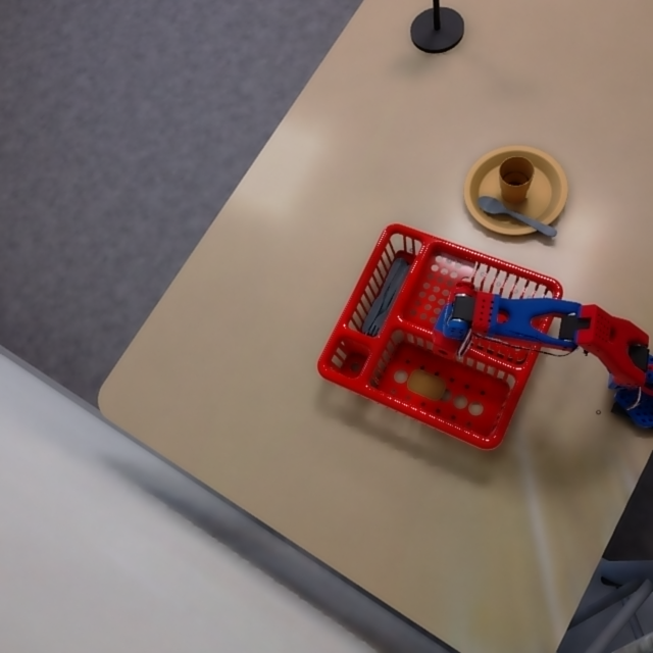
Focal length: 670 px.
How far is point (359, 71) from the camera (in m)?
1.253
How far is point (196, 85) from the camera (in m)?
2.275
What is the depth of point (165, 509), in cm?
110.4
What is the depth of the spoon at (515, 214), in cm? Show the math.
True size ≈ 13.8 cm
Endpoints: (477, 199), (556, 230)
Size in pixels = sqrt((556 - 477)^2 + (230 - 199)^2) = 85 px
Distance = focal length * true size / size in pixels = 670 * 13.8 / 85 = 108.8 cm
